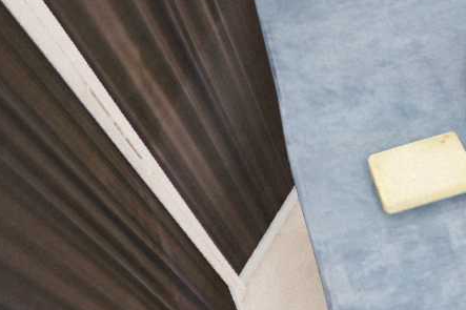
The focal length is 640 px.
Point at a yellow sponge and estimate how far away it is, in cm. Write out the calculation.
Pixel: (418, 161)
Edges: (415, 141), (432, 201)
Span in pixels = √((432 − 415)² + (201 − 141)²) = 62 px
Actual span ≈ 7.6 cm
Distance = focal length × actual span / span in pixels = 640 × 7.6 / 62 = 78.5 cm
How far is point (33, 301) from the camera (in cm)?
43.2
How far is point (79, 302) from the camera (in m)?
0.513
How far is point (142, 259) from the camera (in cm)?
77.7
